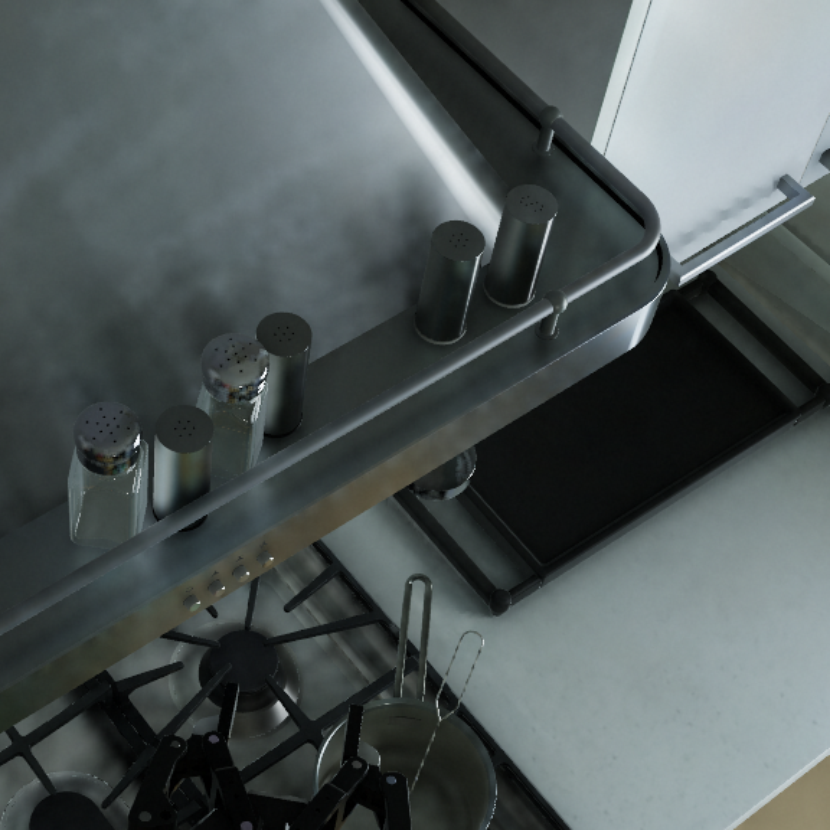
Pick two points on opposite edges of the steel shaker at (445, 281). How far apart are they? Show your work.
Actual span ≈ 3.0 cm
Endpoints: (423, 276), (473, 288)
Span in pixels = √((473 − 423)² + (288 − 276)²) = 51 px
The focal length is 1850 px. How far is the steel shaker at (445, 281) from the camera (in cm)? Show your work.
Distance from the camera = focal length × actual span / span in pixels = 1850 × 3.0 / 51 = 108.8 cm
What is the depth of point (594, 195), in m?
1.221
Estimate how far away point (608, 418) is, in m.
2.081
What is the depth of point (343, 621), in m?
1.886
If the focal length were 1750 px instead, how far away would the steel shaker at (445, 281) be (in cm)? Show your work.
Distance from the camera = focal length × actual span / span in pixels = 1750 × 3.0 / 51 = 102.9 cm
